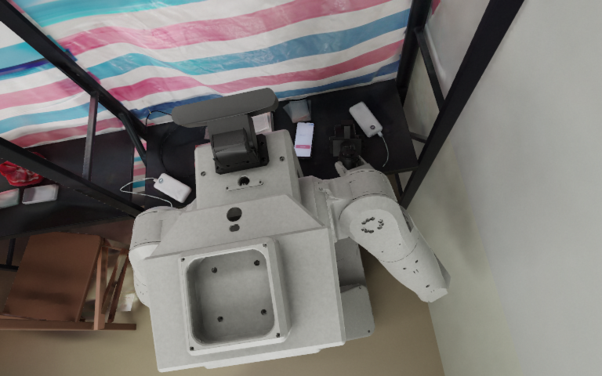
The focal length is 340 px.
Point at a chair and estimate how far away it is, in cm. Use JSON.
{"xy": [41, 281], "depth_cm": 159.5}
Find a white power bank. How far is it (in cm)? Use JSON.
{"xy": [173, 185], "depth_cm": 135.3}
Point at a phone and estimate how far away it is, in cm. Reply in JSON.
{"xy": [306, 143], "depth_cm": 136.4}
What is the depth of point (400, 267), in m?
0.75
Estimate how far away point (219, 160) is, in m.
0.57
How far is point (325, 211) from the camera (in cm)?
62.7
